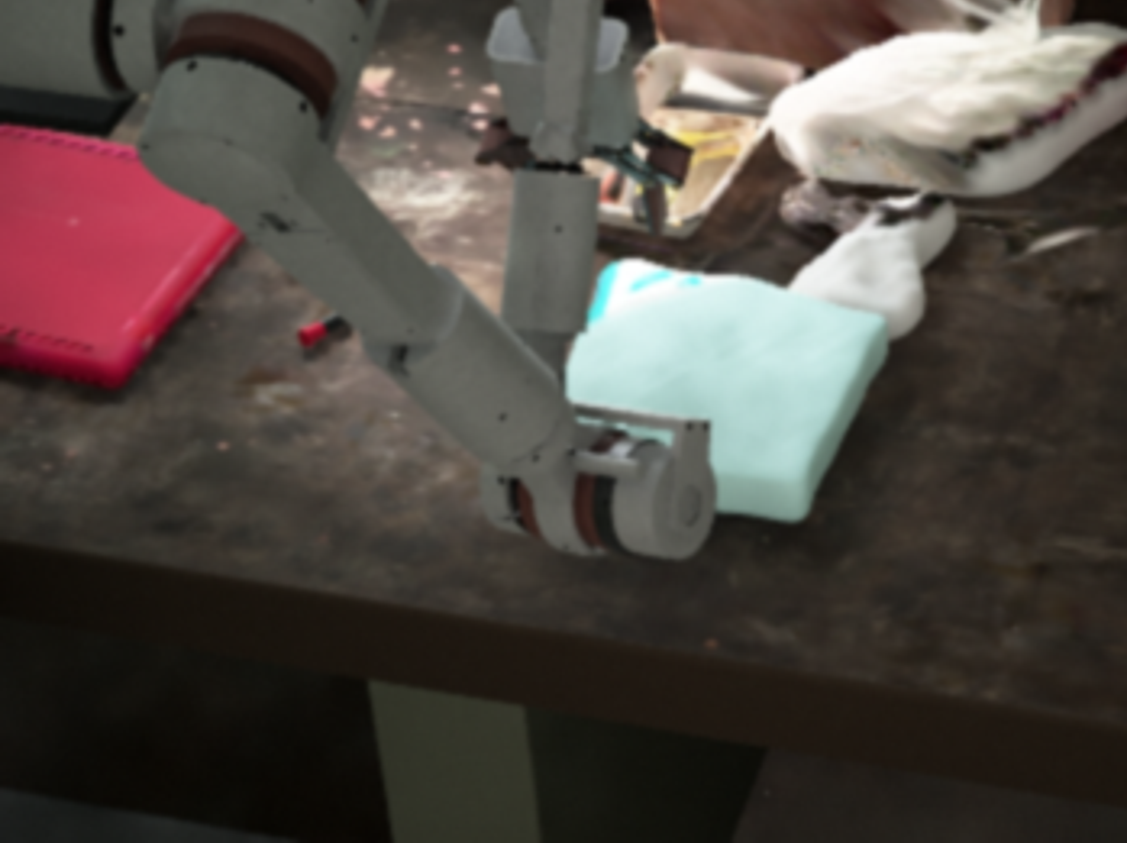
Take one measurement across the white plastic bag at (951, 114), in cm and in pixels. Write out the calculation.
Actual span ≈ 24.7 cm
Edge pixels: (830, 178), (1117, 28)
Span in the image = √((1117 − 830)² + (178 − 28)²) = 324 px
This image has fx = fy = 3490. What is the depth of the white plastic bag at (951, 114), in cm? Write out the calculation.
Depth = focal length × actual span ÷ span in the image = 3490 × 24.7 ÷ 324 = 266.1 cm
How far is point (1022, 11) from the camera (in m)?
2.578
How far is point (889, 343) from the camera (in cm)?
239.7
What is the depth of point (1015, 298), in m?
2.433
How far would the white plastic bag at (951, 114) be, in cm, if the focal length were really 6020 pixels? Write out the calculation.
Depth = focal length × actual span ÷ span in the image = 6020 × 24.7 ÷ 324 = 458.9 cm
